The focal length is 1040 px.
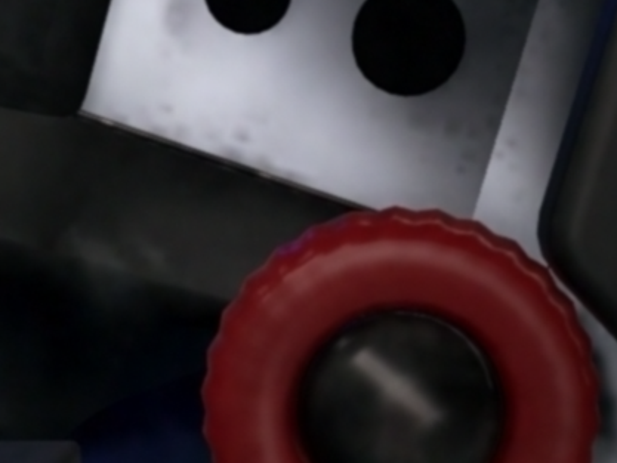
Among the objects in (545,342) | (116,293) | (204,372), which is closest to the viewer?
(545,342)

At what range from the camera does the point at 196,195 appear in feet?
0.573

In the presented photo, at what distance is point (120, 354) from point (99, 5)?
0.331ft

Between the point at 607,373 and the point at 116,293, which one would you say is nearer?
the point at 607,373

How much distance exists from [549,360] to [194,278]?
8.6 centimetres

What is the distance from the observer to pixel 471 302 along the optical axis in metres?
0.099

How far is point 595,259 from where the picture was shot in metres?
0.103

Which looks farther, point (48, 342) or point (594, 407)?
point (48, 342)

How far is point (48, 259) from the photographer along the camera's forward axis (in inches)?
6.92

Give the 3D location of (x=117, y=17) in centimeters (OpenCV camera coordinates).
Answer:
(-1.9, -2.2, 10.6)

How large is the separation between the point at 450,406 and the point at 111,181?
9.3 centimetres

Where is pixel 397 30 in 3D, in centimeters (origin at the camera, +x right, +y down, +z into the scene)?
(0.9, -2.1, 10.7)

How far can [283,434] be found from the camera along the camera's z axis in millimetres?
102

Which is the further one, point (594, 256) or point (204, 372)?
point (204, 372)

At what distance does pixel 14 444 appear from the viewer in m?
0.089

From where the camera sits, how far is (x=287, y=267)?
10.0 centimetres

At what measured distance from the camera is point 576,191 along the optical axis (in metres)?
0.103

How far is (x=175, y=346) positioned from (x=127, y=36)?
91 millimetres

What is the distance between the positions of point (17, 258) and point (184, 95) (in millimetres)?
80

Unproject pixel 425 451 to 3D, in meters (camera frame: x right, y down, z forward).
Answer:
(0.011, 0.021, 0.100)

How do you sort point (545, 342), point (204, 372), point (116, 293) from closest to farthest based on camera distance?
point (545, 342) → point (116, 293) → point (204, 372)

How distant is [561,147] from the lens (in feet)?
0.353
